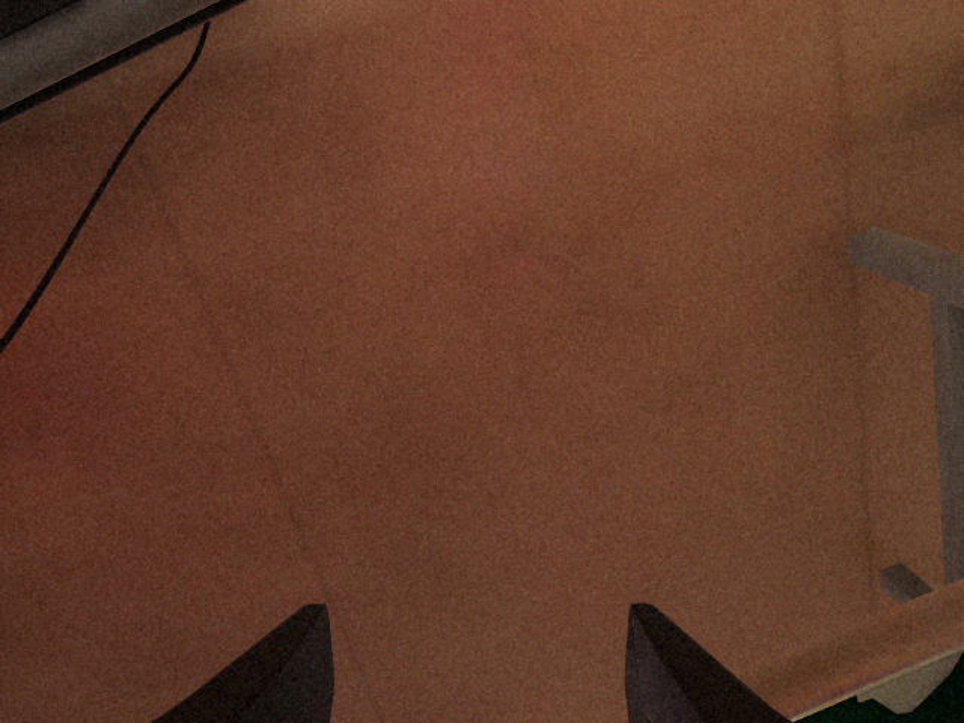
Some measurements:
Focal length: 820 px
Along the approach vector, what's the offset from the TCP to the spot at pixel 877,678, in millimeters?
126
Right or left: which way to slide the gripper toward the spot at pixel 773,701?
right
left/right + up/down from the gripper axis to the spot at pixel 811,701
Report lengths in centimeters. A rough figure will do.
right 11, down 13
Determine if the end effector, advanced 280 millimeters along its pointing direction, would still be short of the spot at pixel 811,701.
no
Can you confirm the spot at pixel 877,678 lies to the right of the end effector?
yes
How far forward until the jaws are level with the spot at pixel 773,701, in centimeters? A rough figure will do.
13
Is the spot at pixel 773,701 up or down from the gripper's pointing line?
down
